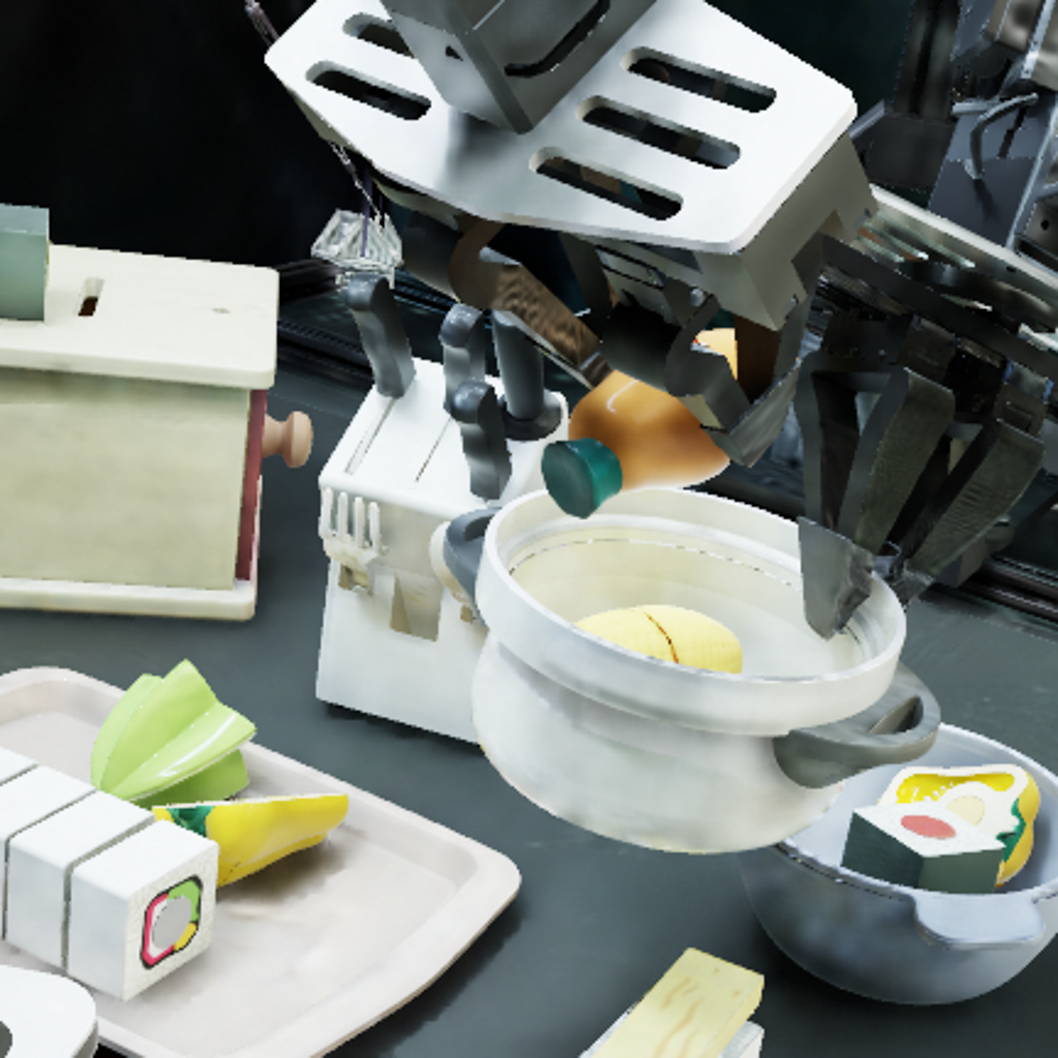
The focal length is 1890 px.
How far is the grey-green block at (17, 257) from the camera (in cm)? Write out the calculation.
True span ≈ 4.7 cm
Edges: (14, 320), (20, 205)
Span in the image = √((20 − 14)² + (320 − 205)²) = 115 px
Depth = focal length × true span / span in the image = 1890 × 4.7 / 115 = 77.2 cm
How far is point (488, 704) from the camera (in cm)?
50.6
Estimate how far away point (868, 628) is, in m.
0.540
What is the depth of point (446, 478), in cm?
66.8
